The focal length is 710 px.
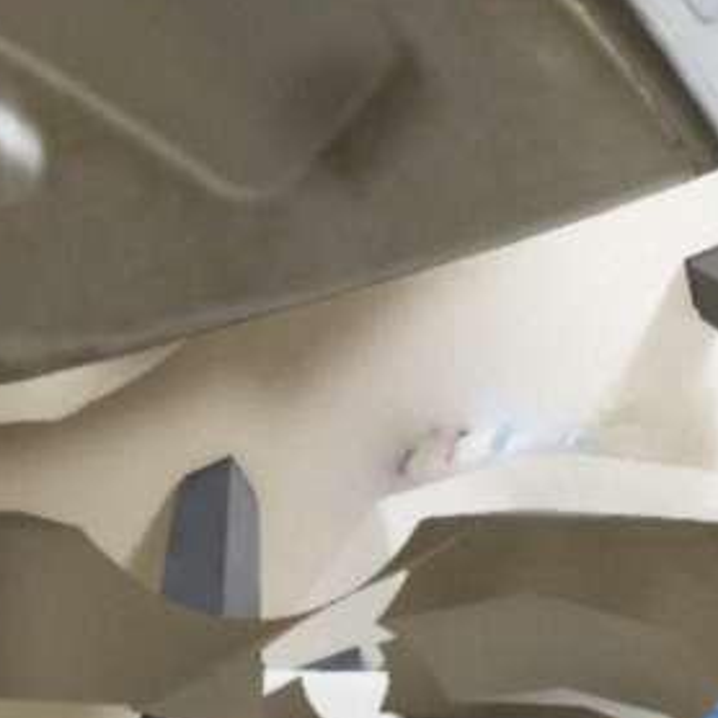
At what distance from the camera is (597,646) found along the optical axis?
0.057ft

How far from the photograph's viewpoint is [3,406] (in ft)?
1.51

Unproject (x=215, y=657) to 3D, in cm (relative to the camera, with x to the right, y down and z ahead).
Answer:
(-0.4, 0.7, 1.6)

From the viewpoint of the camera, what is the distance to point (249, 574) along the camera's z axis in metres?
0.48

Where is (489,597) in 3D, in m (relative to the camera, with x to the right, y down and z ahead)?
(0.003, 0.006, 0.017)

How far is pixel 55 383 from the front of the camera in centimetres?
45.5

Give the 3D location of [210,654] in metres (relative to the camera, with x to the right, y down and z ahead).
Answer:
(-0.004, 0.007, 0.016)

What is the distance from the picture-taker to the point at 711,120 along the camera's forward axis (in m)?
0.16

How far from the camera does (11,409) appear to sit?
46.1 cm

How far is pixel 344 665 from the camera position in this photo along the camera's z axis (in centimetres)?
29.6

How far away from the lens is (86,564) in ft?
0.05

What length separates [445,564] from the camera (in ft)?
0.06
